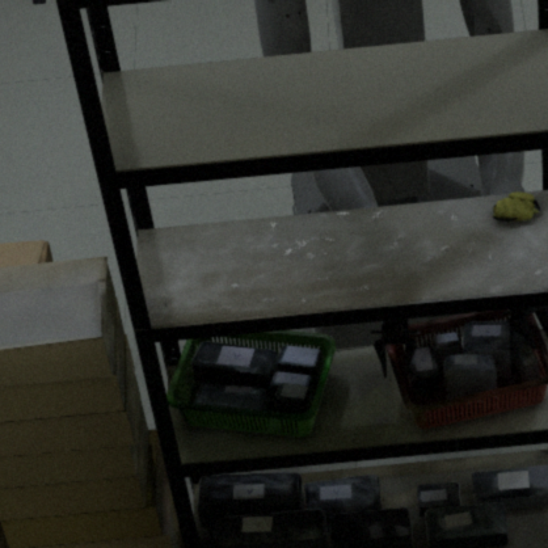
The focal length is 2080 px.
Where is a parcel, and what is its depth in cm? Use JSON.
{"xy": [535, 484], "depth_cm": 489.2}
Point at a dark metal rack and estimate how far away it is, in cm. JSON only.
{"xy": [536, 104], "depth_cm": 393.3}
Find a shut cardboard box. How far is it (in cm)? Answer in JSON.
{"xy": [64, 479], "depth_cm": 454.9}
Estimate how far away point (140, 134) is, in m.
3.969
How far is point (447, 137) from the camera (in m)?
3.891
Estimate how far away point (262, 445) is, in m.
4.544
